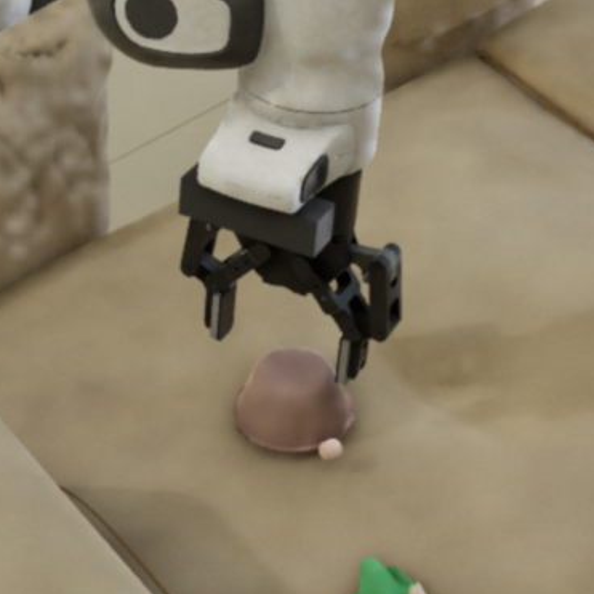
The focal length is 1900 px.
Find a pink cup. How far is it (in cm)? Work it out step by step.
Location: (279, 388)
Opposite edges: (243, 384), (352, 420)
Size in the image = sqrt((352 - 243)**2 + (420 - 384)**2) = 115 px
Physical size ~ 7.6 cm
Distance from the camera = focal length * physical size / size in the image = 1900 * 7.6 / 115 = 125.6 cm
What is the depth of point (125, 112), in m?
2.135
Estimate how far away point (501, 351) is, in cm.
132.4
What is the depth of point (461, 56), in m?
1.632
